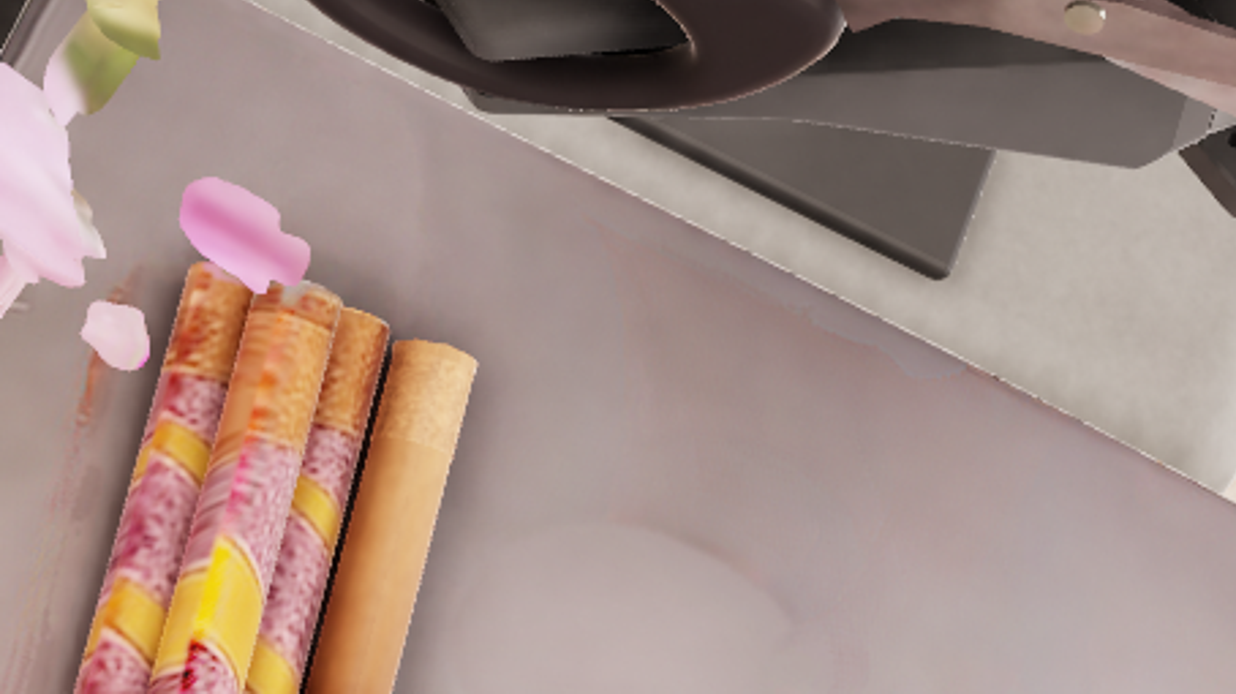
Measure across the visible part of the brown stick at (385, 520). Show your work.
True size ≈ 1.8 cm
Edges: (351, 512), (432, 532)
Size in pixels = √((432 − 351)² + (532 − 512)²) = 83 px
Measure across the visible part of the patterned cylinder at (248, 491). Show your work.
True size ≈ 1.8 cm
Edges: (204, 480), (290, 503)
Size in pixels = √((290 − 204)² + (503 − 480)²) = 89 px
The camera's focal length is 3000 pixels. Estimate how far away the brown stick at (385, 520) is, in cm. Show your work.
Depth = focal length × true size ÷ size in pixels = 3000 × 1.8 ÷ 83 = 65.1 cm
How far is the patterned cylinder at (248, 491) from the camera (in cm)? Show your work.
Depth = focal length × true size ÷ size in pixels = 3000 × 1.8 ÷ 89 = 60.7 cm
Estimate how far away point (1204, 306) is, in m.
1.064
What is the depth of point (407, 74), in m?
0.997
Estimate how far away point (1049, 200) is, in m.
1.054
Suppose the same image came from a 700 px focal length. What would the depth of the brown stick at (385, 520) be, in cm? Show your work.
Depth = focal length × true size ÷ size in pixels = 700 × 1.8 ÷ 83 = 15.2 cm
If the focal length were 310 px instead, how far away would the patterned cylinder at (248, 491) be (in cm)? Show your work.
Depth = focal length × true size ÷ size in pixels = 310 × 1.8 ÷ 89 = 6.3 cm
